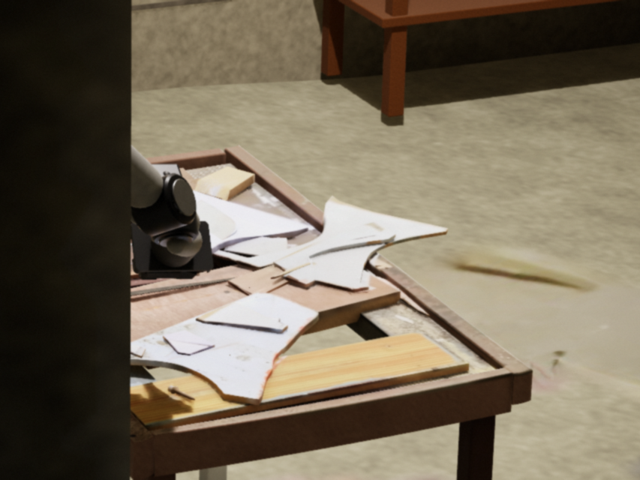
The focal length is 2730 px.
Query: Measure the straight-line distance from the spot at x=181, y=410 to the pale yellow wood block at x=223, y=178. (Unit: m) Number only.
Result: 0.82
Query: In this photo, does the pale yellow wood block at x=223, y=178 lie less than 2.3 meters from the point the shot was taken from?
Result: no
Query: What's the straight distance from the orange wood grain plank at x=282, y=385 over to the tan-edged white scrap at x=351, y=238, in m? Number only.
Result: 0.48
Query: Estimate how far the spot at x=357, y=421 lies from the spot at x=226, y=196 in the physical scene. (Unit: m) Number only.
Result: 0.76
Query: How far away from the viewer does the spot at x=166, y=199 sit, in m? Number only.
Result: 3.22
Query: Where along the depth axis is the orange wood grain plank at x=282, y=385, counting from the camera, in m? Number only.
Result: 3.49
